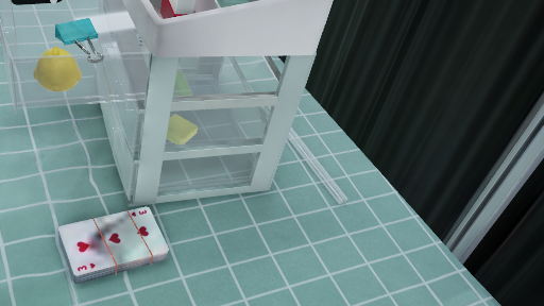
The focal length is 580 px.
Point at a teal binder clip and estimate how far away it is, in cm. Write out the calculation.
Position in the image: (88, 32)
Endpoints: (55, 36), (97, 36)
Size in the image = 97 - 55 = 42 px
Physical size ≈ 3.7 cm
Distance = focal length · physical size / size in the image = 580 · 3.7 / 42 = 51.1 cm
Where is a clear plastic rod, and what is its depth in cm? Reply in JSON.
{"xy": [305, 152], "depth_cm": 67.6}
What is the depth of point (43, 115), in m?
0.628
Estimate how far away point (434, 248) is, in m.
0.624
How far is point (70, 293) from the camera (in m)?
0.484
